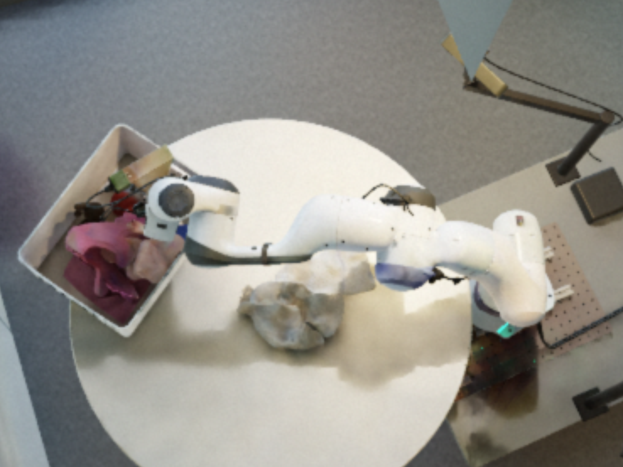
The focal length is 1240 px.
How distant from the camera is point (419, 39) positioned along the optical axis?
13.853 feet

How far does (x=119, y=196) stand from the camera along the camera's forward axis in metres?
2.793

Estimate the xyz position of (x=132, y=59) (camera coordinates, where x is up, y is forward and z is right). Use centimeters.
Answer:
(58.4, 412.9, -60.0)

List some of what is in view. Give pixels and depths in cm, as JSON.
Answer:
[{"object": "crumpled towel", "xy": [277, 302], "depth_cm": 278.3}, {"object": "pink cloth", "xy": [112, 299], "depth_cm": 275.0}]

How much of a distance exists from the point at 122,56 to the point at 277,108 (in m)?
0.552

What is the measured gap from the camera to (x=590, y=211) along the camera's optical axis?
10.156ft

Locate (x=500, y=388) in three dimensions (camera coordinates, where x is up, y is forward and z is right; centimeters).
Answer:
(-37.4, 301.5, 45.6)

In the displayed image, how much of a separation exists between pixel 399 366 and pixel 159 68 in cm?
172.5

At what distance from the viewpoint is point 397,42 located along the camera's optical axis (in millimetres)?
4213

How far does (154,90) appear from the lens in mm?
4106

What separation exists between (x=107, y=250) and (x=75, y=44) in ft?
5.277

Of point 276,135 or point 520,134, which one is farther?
point 520,134

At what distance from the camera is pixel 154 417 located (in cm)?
274.2

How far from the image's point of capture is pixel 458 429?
2.982 meters

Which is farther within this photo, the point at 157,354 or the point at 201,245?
the point at 157,354

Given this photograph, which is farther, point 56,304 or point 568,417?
point 56,304

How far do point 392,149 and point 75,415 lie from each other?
4.385 ft

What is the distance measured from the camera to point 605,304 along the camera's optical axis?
3088 mm
